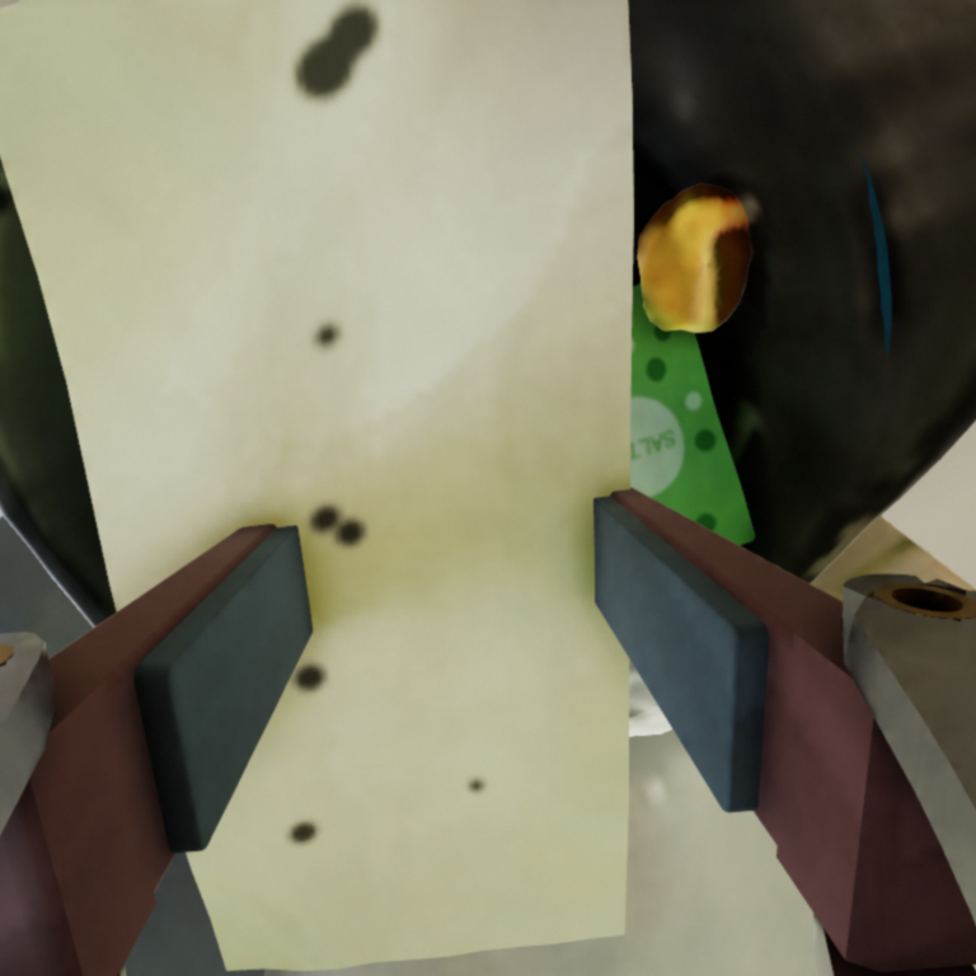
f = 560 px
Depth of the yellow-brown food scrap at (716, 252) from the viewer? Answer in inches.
7.2

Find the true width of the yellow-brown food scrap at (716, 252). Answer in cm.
3.8

